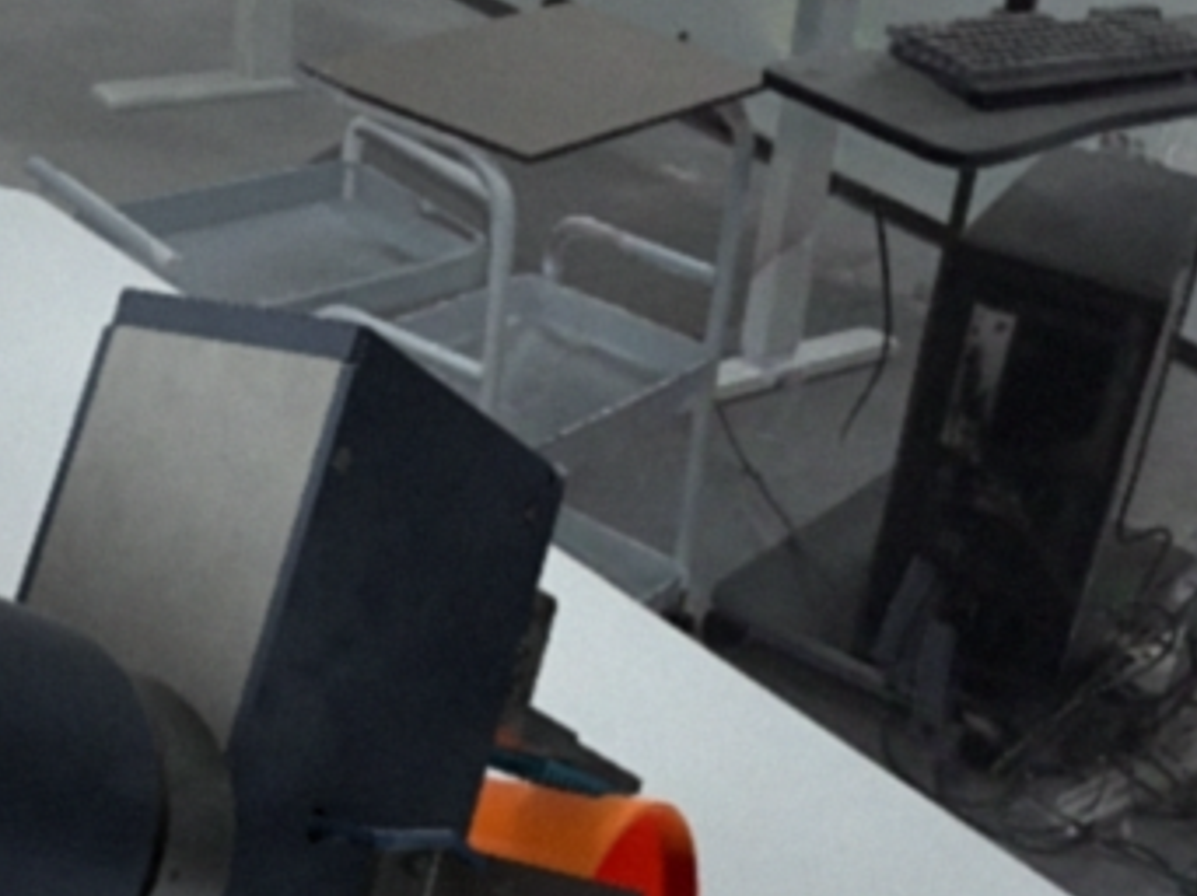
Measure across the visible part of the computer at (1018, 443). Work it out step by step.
Actual size: about 22.3 cm
Edge pixels: (910, 411), (1125, 475)
Size in the image = sqrt((1125 - 910)^2 + (475 - 411)^2) = 224 px
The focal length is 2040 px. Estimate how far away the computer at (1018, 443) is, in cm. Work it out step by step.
Depth = focal length * actual size / size in the image = 2040 * 22.3 / 224 = 203.1 cm
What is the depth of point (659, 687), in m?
0.906
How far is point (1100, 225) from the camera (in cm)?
206.0
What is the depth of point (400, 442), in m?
0.301
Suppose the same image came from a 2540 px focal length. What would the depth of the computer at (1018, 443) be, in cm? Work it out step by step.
Depth = focal length * actual size / size in the image = 2540 * 22.3 / 224 = 252.9 cm
